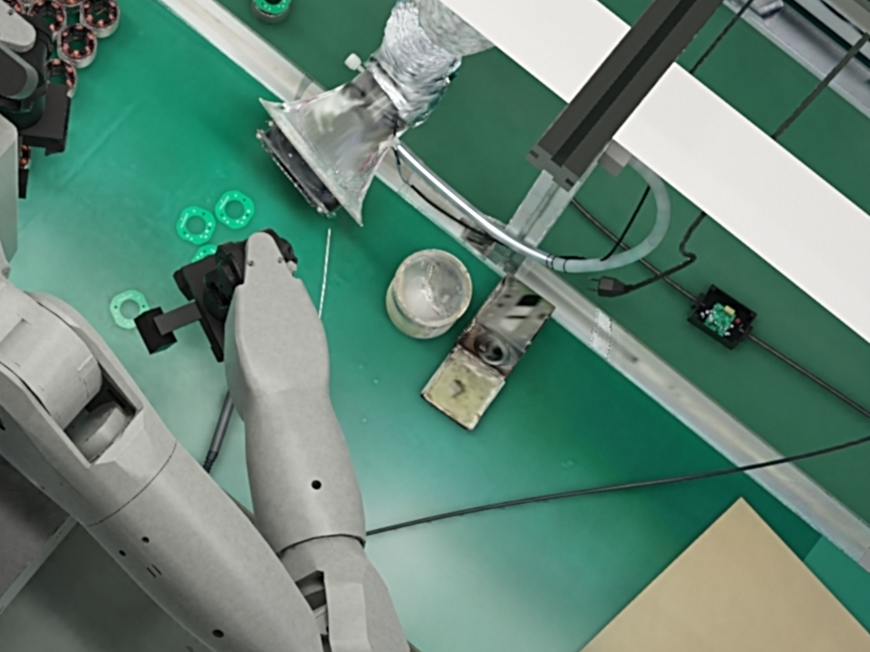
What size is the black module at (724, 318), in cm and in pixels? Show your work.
True size ≈ 7.2 cm
Edge pixels: (696, 299), (748, 335)
Size in the image = √((748 - 696)² + (335 - 299)²) = 63 px
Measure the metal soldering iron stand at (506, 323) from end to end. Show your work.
True size ≈ 10.0 cm
Edge pixels: (479, 361), (532, 289)
Size in the image = √((532 - 479)² + (361 - 289)²) = 89 px
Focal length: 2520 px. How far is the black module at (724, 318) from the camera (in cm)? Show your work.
Depth = focal length · true size / size in the image = 2520 · 7.2 / 63 = 288.0 cm
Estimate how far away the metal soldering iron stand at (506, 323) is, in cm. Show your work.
Depth = focal length · true size / size in the image = 2520 · 10.0 / 89 = 283.1 cm
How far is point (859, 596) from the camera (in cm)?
283.3
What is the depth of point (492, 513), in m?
2.814
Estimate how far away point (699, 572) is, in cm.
281.7
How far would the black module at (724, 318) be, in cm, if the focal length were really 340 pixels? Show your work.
Depth = focal length · true size / size in the image = 340 · 7.2 / 63 = 38.9 cm
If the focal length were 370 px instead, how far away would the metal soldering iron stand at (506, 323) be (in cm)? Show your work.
Depth = focal length · true size / size in the image = 370 · 10.0 / 89 = 41.6 cm
